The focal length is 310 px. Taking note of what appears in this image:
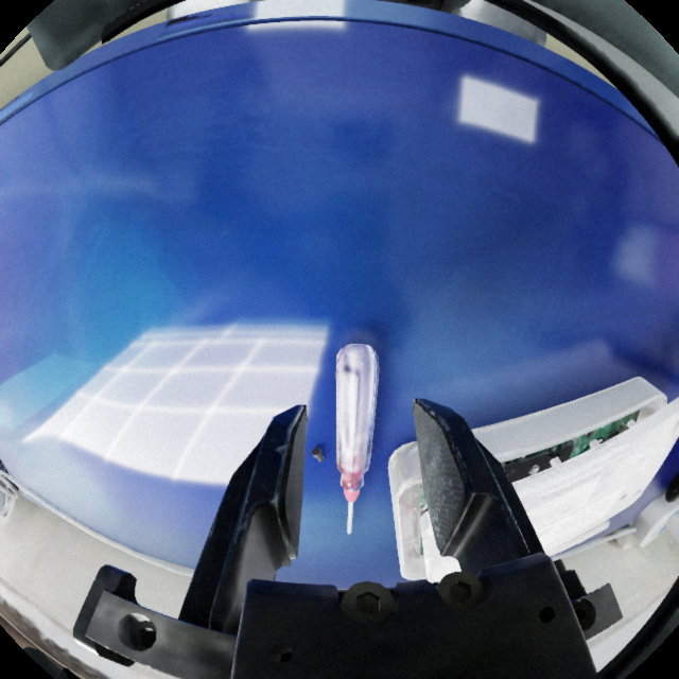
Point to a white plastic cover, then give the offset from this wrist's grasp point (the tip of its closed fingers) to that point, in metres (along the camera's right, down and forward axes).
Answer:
(582, 482), offset (0.098, 0.038, -0.013)

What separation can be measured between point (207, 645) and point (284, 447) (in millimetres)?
47

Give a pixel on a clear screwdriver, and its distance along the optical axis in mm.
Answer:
(352, 450), 126 mm

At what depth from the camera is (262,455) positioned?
63mm

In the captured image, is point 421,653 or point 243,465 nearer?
point 421,653

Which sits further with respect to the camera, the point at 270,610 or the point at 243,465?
the point at 243,465

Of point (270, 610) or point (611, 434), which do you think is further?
point (611, 434)

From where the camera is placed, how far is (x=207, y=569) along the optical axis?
0.041m

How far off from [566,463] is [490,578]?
0.116 meters

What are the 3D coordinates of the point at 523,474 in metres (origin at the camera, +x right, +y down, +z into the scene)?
(0.101, 0.075, 0.136)

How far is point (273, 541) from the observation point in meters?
0.056

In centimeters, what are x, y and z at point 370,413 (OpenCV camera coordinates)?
(1.3, 3.0, 12.1)

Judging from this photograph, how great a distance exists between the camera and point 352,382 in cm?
11.3

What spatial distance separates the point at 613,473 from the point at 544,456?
4.2 cm

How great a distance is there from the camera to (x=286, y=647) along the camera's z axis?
0.018m

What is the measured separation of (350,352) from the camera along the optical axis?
0.114m

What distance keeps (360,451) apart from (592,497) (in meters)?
0.129

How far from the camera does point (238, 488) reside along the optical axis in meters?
0.061

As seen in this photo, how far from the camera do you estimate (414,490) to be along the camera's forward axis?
0.155 metres
